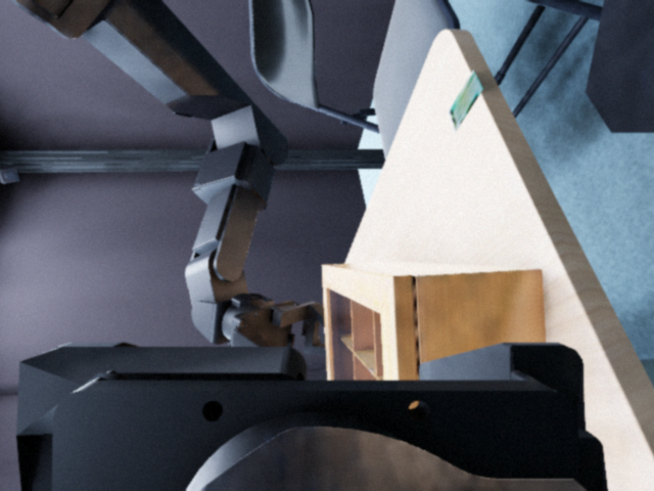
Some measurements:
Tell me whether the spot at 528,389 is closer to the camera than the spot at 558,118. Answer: Yep
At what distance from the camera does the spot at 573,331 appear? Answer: 187 mm
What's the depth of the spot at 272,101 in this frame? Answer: 1815 mm
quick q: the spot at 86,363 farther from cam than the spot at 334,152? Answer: Nope
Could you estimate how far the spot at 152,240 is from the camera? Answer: 1779 mm
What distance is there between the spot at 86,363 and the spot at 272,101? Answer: 1897 mm
